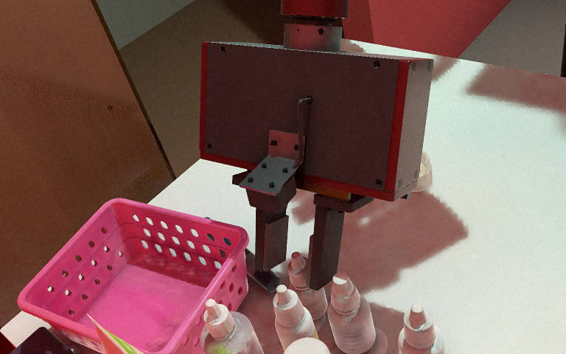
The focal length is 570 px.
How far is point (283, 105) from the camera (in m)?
0.364
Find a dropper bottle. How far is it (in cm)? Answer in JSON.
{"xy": [343, 325], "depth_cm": 38.7}
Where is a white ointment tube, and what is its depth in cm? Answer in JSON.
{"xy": [116, 345], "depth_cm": 30.1}
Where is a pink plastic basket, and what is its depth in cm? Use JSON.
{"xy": [161, 321], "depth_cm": 46.9}
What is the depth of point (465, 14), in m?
1.962
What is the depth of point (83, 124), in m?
0.844
